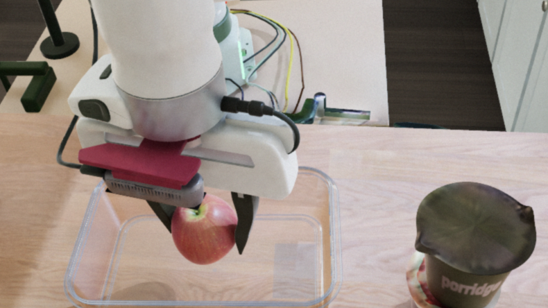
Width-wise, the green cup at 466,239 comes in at 4 inches.
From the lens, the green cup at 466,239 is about 21 inches away.
